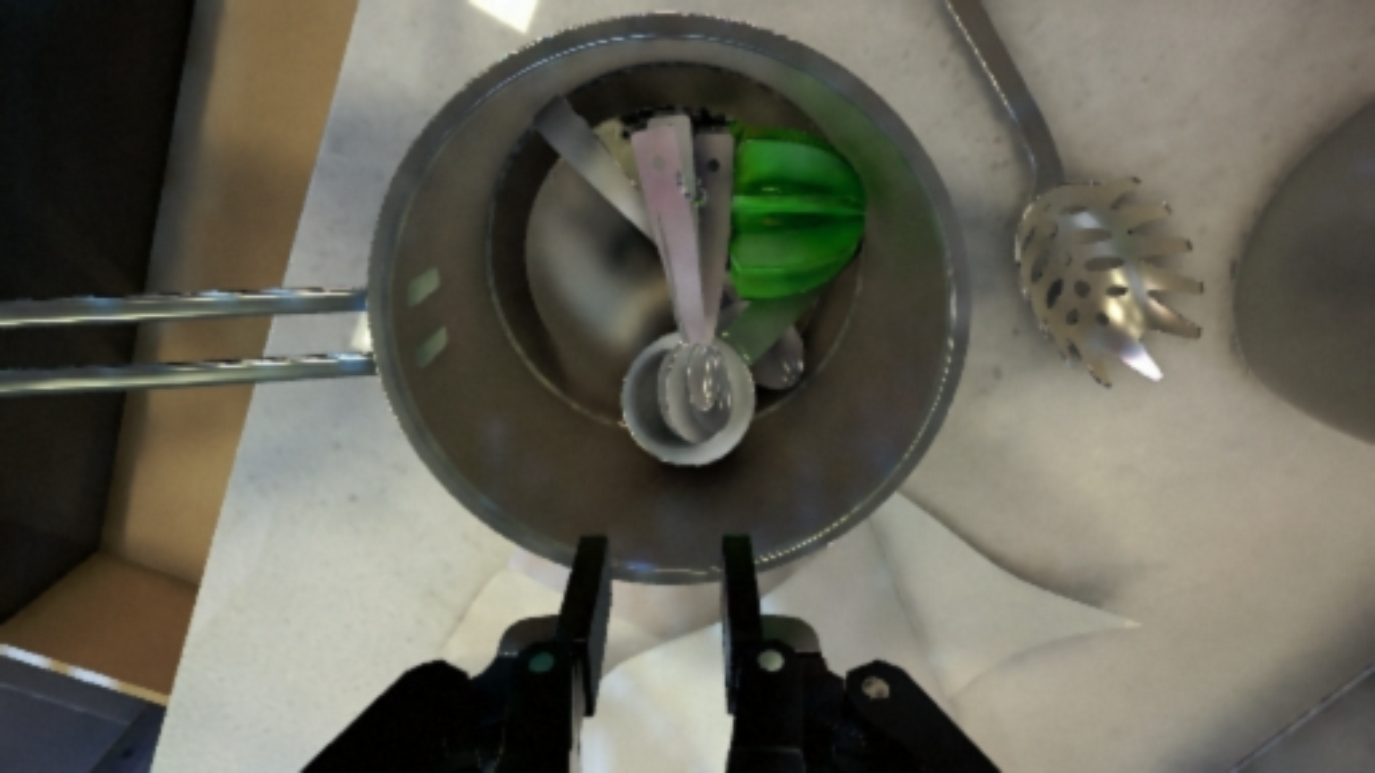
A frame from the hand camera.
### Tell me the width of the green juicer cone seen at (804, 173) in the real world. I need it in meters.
Around 0.046 meters, I'd say.

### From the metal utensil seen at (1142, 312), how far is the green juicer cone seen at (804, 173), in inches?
They're about 6.7 inches apart.

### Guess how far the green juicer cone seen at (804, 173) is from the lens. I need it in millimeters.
I'd say 219 millimeters.

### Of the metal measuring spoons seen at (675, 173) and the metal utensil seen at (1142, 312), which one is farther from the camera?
The more distant is the metal utensil.

